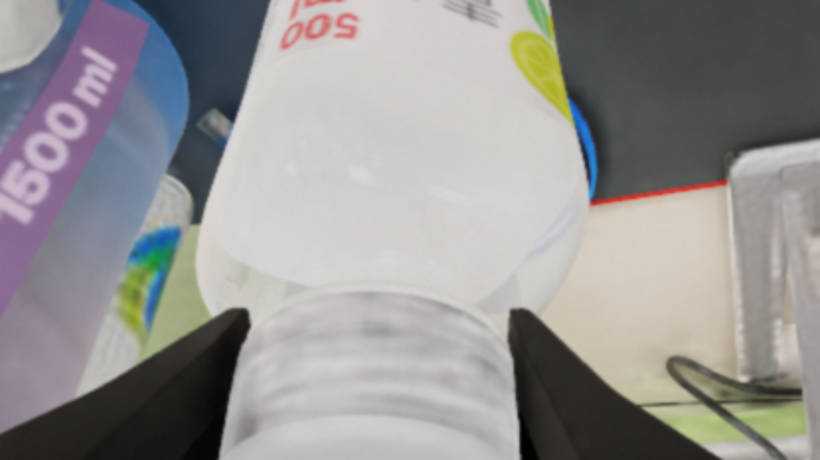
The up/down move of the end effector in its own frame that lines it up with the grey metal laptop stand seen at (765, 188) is 11 cm down.
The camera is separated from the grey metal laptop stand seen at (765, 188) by 39 cm.
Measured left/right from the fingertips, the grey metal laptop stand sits 17 cm right.
